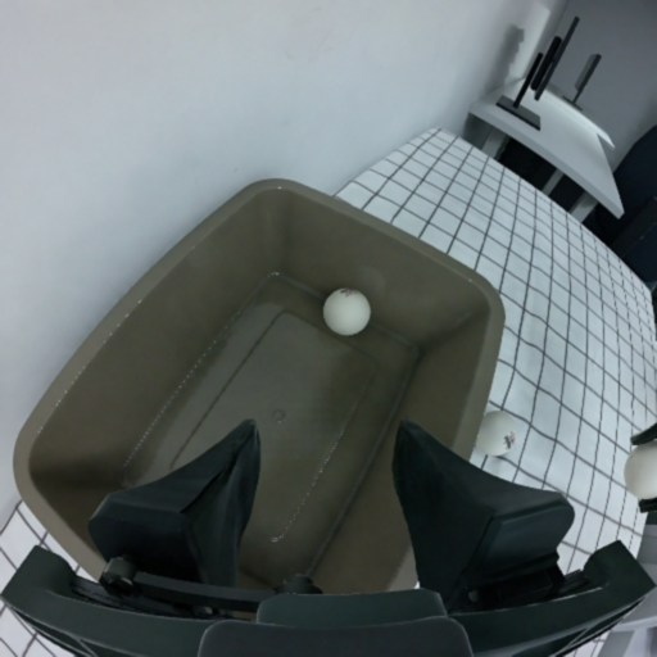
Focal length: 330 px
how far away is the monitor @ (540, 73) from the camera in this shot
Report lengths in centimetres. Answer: 60.4
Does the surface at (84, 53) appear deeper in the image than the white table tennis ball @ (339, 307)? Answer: nope
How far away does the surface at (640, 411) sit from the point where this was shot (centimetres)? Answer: 31.6
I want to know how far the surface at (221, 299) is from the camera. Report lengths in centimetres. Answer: 26.1
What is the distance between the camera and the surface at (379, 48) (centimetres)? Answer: 25.4
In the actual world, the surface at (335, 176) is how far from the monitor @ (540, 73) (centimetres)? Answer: 83.8
